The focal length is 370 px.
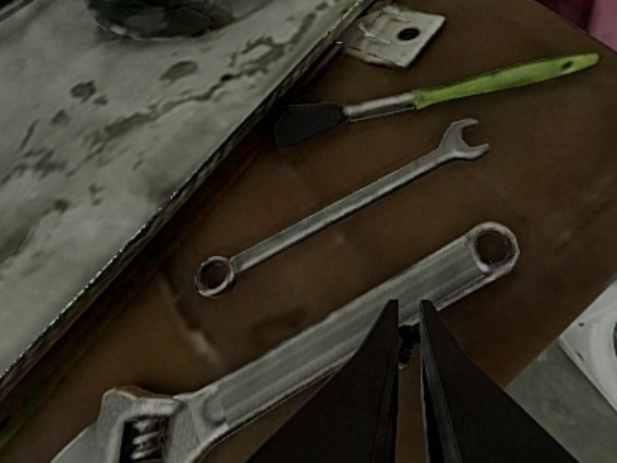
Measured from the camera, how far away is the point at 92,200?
0.172 m

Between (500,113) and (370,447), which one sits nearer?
(370,447)

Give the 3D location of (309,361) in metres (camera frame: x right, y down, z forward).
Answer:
(0.005, 0.041, 0.143)

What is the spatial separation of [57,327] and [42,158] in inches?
3.45

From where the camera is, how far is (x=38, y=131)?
0.642 feet

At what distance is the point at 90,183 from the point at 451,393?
0.166 metres

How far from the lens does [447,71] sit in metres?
0.169

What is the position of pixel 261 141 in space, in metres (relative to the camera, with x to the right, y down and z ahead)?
(-0.019, -0.049, 0.184)

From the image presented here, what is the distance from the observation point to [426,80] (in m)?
0.171

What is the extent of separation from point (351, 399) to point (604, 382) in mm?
1040

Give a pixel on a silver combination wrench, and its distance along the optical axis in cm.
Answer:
(357, 201), 15.8 cm

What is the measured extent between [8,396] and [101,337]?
0.035m

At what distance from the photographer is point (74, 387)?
0.565 feet

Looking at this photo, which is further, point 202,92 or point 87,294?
point 202,92

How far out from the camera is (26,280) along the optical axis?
168mm

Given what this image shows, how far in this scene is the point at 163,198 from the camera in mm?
169

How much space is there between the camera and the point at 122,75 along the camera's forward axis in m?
0.194

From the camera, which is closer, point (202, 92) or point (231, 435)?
point (231, 435)
